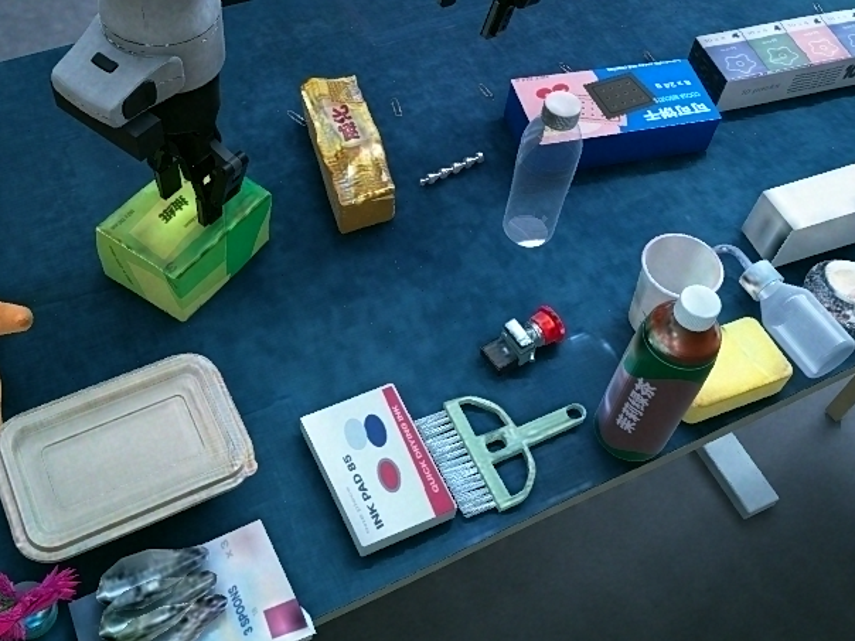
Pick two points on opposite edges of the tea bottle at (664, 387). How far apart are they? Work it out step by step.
Real size: about 6.5 cm
Edges: (618, 364), (692, 401)
Size in pixels = sqrt((692 - 618)^2 + (401 - 364)^2) = 83 px
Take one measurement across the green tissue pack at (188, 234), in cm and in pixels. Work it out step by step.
Real size: about 11.4 cm
Edges: (143, 189), (231, 277)
Size in pixels = sqrt((231 - 143)^2 + (277 - 189)^2) = 124 px
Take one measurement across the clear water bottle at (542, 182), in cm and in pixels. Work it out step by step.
Real size: about 5.2 cm
Edges: (514, 174), (567, 190)
Size in pixels = sqrt((567 - 514)^2 + (190 - 174)^2) = 55 px
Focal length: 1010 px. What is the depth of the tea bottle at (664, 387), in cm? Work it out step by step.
Distance from the camera = focal length * real size / size in pixels = 1010 * 6.5 / 83 = 79.1 cm
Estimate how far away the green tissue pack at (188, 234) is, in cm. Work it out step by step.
Distance from the camera = focal length * real size / size in pixels = 1010 * 11.4 / 124 = 92.9 cm
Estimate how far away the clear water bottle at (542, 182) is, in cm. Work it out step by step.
Distance from the camera = focal length * real size / size in pixels = 1010 * 5.2 / 55 = 95.5 cm
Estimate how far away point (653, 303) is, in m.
0.914
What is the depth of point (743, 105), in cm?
115.2
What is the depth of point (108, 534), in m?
0.758
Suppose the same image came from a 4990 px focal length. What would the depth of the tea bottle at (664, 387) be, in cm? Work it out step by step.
Distance from the camera = focal length * real size / size in pixels = 4990 * 6.5 / 83 = 390.8 cm
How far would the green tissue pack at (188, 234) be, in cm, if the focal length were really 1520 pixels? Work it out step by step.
Distance from the camera = focal length * real size / size in pixels = 1520 * 11.4 / 124 = 139.7 cm
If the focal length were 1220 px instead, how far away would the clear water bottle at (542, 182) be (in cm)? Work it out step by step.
Distance from the camera = focal length * real size / size in pixels = 1220 * 5.2 / 55 = 115.3 cm
